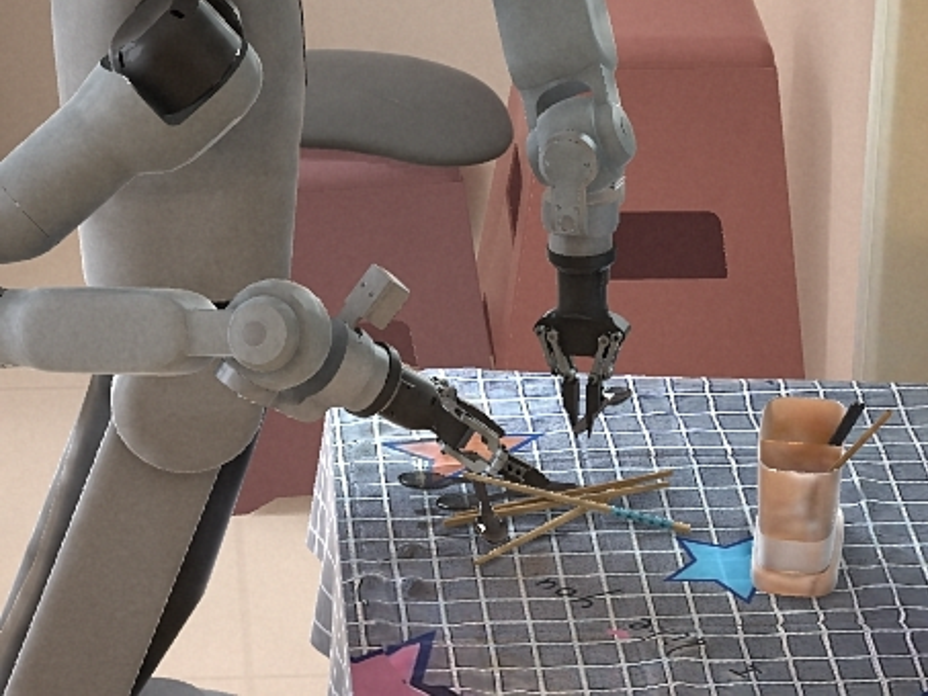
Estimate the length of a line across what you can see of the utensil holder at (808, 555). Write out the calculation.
True size ≈ 7.9 cm
Edge pixels: (758, 494), (839, 498)
Size in pixels = √((839 − 758)² + (498 − 494)²) = 81 px
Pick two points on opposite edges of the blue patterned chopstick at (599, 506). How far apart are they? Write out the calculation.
True size ≈ 24.0 cm
Edge pixels: (462, 472), (690, 529)
Size in pixels = √((690 − 462)² + (529 − 472)²) = 235 px
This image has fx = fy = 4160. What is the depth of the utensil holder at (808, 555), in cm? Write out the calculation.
Distance from the camera = focal length × true size ÷ size in pixels = 4160 × 7.9 ÷ 81 = 405.7 cm
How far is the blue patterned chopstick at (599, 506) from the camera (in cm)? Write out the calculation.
Distance from the camera = focal length × true size ÷ size in pixels = 4160 × 24.0 ÷ 235 = 424.9 cm
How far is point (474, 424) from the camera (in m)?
3.645
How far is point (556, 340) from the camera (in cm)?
406.0
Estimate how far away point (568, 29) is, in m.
3.998
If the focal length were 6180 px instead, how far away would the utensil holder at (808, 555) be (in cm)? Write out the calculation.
Distance from the camera = focal length × true size ÷ size in pixels = 6180 × 7.9 ÷ 81 = 602.7 cm
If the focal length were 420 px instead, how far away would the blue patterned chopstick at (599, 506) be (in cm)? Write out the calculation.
Distance from the camera = focal length × true size ÷ size in pixels = 420 × 24.0 ÷ 235 = 42.9 cm
